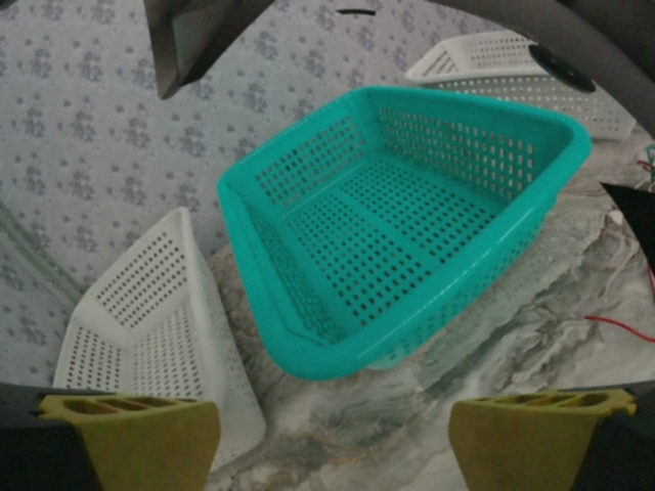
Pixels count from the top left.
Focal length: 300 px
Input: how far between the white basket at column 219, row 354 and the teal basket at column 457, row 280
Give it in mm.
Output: ~133mm
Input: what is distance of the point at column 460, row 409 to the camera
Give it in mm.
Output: ~74mm
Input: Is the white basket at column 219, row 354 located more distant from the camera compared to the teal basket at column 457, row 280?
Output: yes
